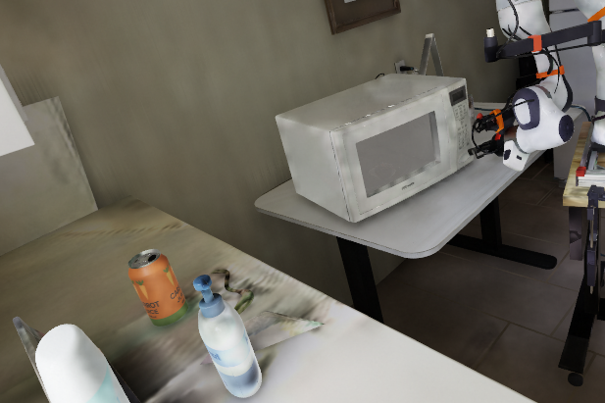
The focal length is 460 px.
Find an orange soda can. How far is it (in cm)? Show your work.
Pixel: (157, 296)
Edges: (140, 252), (175, 321)
Span in pixels = sqrt((175 - 140)**2 + (321 - 252)**2) = 77 px
Actual span ~ 13.5 cm
Depth = focal length * actual span / span in pixels = 460 * 13.5 / 77 = 80.6 cm
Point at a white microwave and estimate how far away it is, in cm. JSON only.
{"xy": [399, 138], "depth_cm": 136.2}
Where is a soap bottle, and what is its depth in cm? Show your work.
Pixel: (217, 322)
Edges: (198, 276), (251, 396)
Span in pixels = sqrt((251 - 198)**2 + (396 - 276)**2) = 131 px
Actual span ~ 17.9 cm
Depth = focal length * actual span / span in pixels = 460 * 17.9 / 131 = 62.9 cm
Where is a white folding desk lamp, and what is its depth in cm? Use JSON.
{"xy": [428, 44], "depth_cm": 199.3}
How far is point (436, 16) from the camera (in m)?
2.407
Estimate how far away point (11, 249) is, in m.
1.244
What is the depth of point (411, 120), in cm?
136.8
